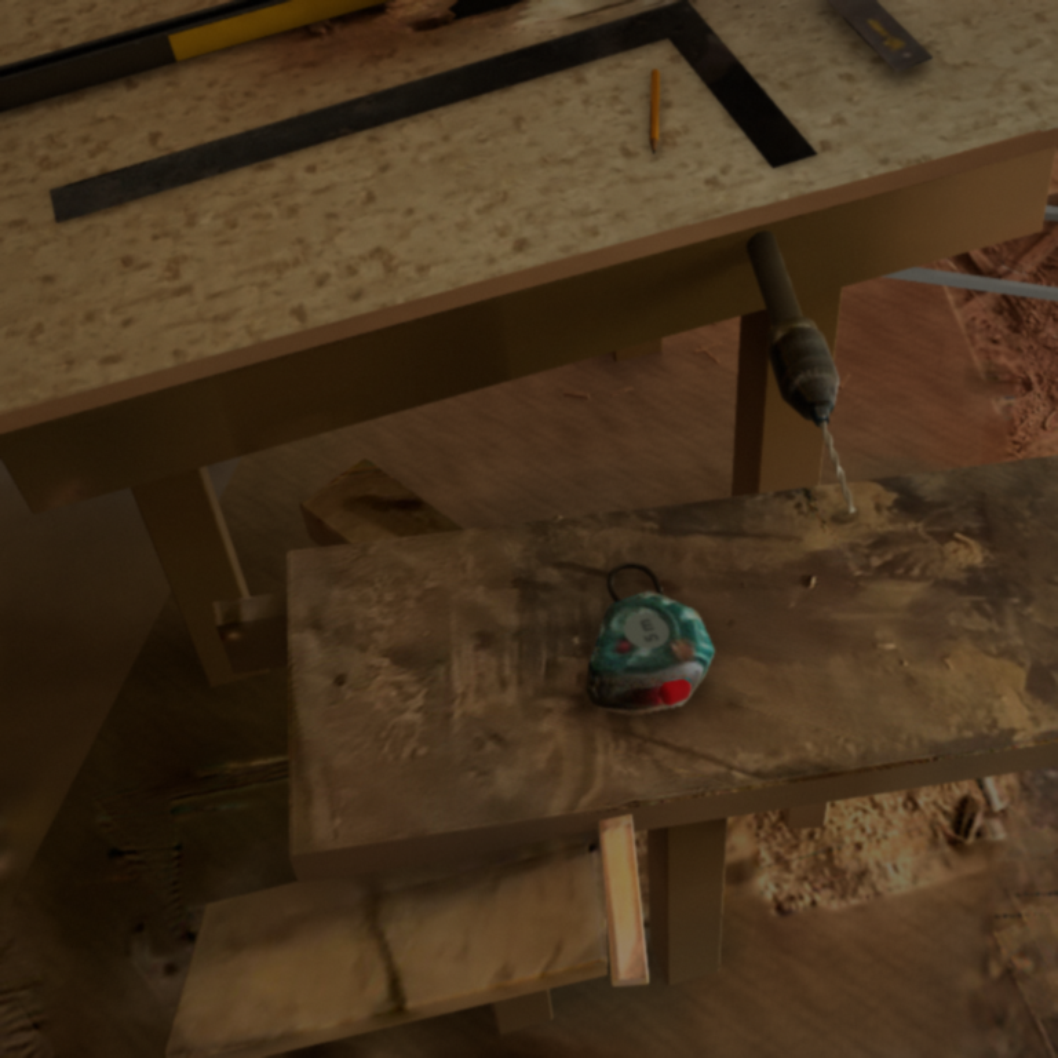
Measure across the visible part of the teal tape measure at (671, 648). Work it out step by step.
Physical span ≈ 7.3 cm
Endpoints: (599, 632), (712, 657)
Span in pixels = sqrt((712 - 599)^2 + (657 - 632)^2) = 116 px
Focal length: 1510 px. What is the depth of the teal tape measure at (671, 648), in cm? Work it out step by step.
Distance = focal length * physical span / span in pixels = 1510 * 7.3 / 116 = 95.0 cm
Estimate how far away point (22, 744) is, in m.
1.714
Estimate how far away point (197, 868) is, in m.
1.596
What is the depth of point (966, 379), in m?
2.008
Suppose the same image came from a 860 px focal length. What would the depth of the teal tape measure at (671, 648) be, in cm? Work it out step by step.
Distance = focal length * physical span / span in pixels = 860 * 7.3 / 116 = 54.1 cm
